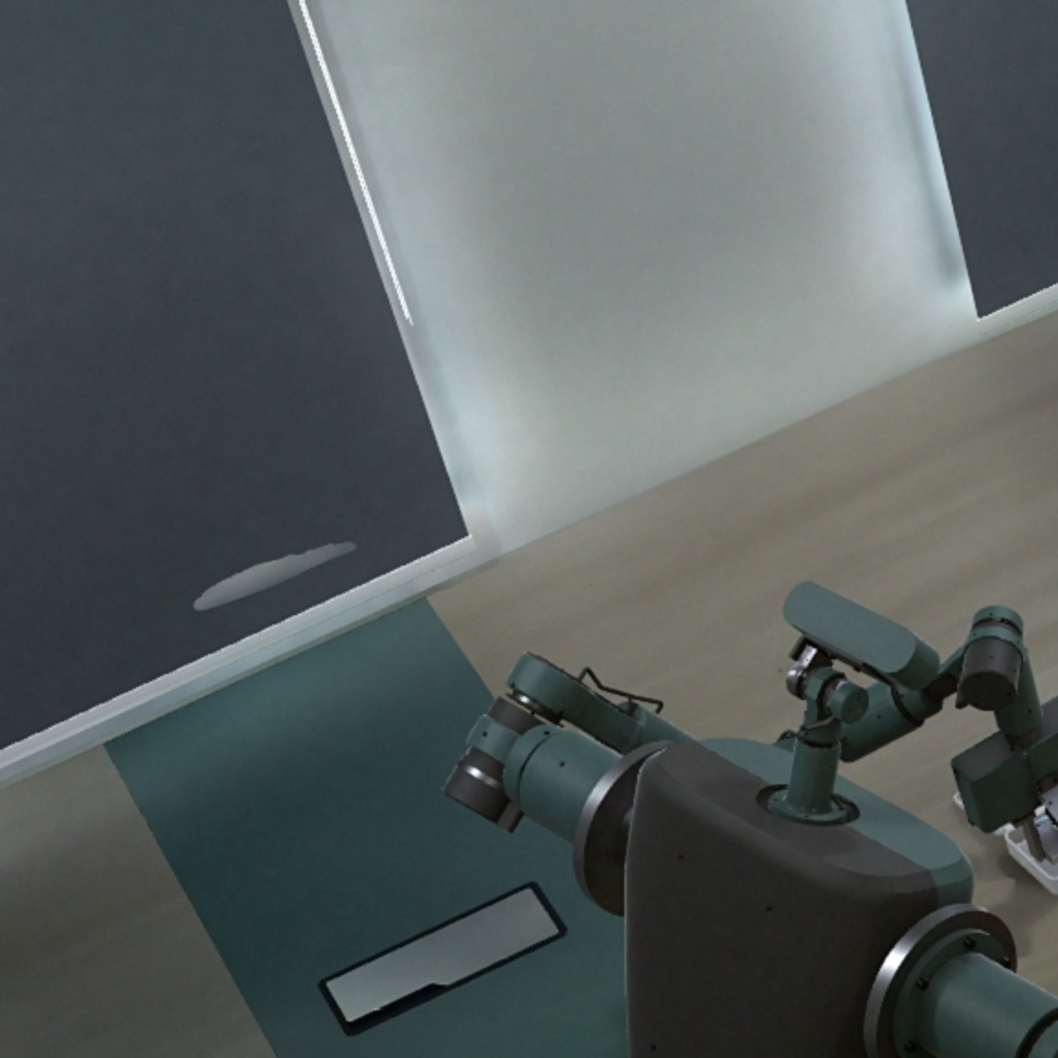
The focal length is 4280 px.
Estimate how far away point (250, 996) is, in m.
4.47
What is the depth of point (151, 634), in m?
4.81
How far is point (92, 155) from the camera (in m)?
4.48
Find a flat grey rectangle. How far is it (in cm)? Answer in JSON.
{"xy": [452, 961], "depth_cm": 443.5}
